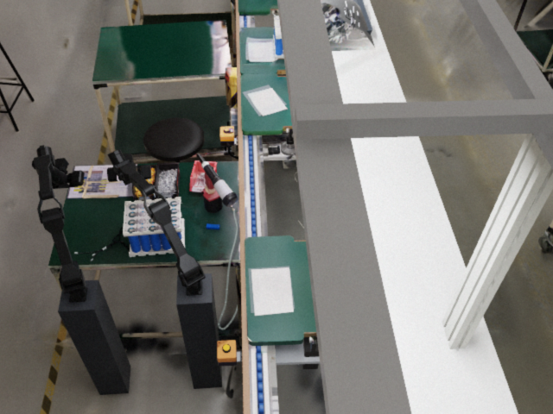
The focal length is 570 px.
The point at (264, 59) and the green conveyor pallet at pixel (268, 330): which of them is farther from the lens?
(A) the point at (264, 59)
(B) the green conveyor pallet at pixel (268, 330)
(A)

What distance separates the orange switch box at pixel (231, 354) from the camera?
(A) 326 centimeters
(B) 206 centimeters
(B)

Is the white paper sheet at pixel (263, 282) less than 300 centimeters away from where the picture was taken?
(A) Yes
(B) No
(A)

